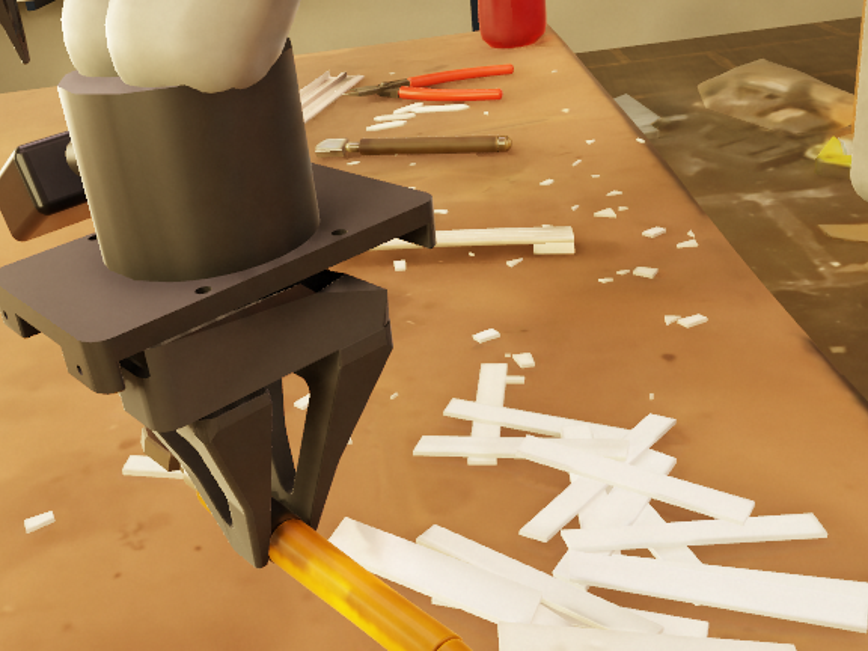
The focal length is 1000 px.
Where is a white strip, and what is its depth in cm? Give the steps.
Pixel: (770, 526)
Edges: (565, 542), (821, 525)
Apparent size = sqrt((821 - 565)^2 + (542 - 525)^2) = 257 px
Real size: about 9.0 cm
Depth = focal length * real size / apparent size = 1000 * 9.0 / 257 = 35.0 cm
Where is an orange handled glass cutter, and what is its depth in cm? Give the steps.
Pixel: (299, 552)
Edges: (342, 613), (372, 573)
Apparent size = sqrt((372 - 342)^2 + (613 - 573)^2) = 50 px
Real size: about 1.3 cm
Depth = focal length * real size / apparent size = 1000 * 1.3 / 50 = 26.0 cm
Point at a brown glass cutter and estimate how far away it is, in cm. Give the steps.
Pixel: (437, 145)
Edges: (315, 148), (512, 142)
Apparent size = sqrt((512 - 315)^2 + (148 - 142)^2) = 197 px
Real size: about 17.0 cm
Depth = focal length * real size / apparent size = 1000 * 17.0 / 197 = 86.3 cm
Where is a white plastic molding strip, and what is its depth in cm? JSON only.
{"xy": [329, 89], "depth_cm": 110.2}
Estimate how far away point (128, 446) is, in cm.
47.4
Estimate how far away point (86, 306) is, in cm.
22.9
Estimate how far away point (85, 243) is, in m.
0.268
